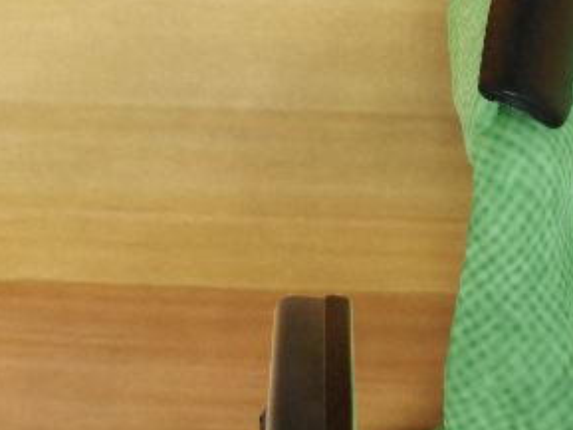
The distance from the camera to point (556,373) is 8.4 inches.
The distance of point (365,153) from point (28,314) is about 2.4 inches.
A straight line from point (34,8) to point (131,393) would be 2.6 inches long.
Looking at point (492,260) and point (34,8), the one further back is point (34,8).
